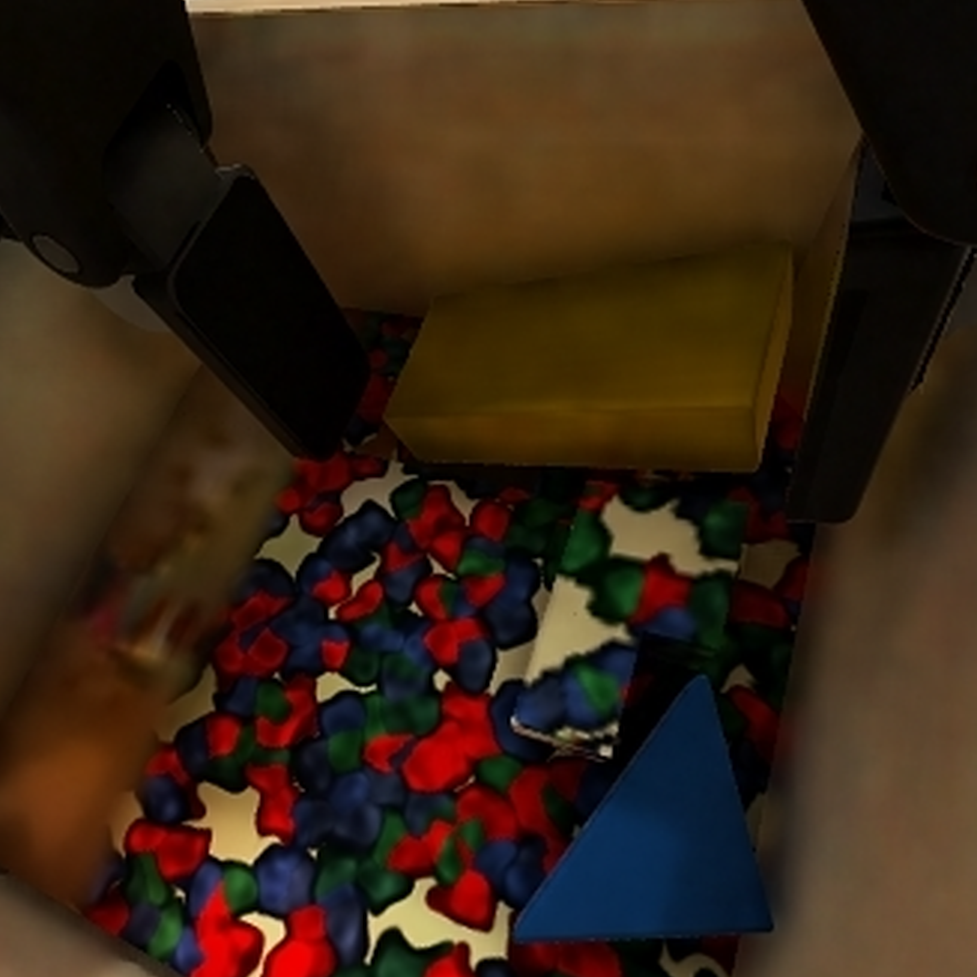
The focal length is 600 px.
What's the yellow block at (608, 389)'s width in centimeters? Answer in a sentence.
The yellow block at (608, 389) is roughly 3.2 cm across.
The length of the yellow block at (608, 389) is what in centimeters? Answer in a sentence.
The overall length of the yellow block at (608, 389) works out to 5.9 cm.
